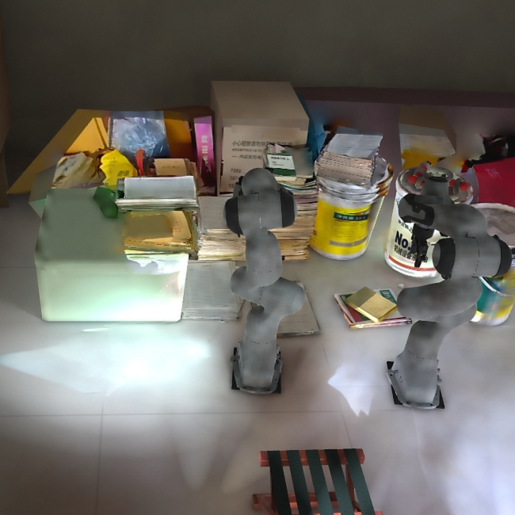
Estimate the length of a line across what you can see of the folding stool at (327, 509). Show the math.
Physical span ≈ 28.9 cm
Opposite edges: (264, 512), (373, 508)
Span in pixels = √((373 - 264)² + (512 - 508)²) = 109 px
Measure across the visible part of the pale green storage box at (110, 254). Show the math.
Physical span ≈ 53.3 cm
Opposite edges: (34, 254), (188, 254)
Span in pixels = 188 - 34 = 154 px
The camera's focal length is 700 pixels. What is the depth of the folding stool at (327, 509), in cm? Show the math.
Distance from the camera = focal length × physical span / span in pixels = 700 × 28.9 / 109 = 185.6 cm
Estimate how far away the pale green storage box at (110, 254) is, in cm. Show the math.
Distance from the camera = focal length × physical span / span in pixels = 700 × 53.3 / 154 = 242.3 cm
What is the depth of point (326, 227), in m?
3.00
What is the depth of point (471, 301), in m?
2.02
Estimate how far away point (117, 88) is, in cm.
344.0
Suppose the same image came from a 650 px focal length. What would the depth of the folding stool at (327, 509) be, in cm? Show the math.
Distance from the camera = focal length × physical span / span in pixels = 650 × 28.9 / 109 = 172.3 cm
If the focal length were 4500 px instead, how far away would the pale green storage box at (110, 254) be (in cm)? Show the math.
Distance from the camera = focal length × physical span / span in pixels = 4500 × 53.3 / 154 = 1557.5 cm
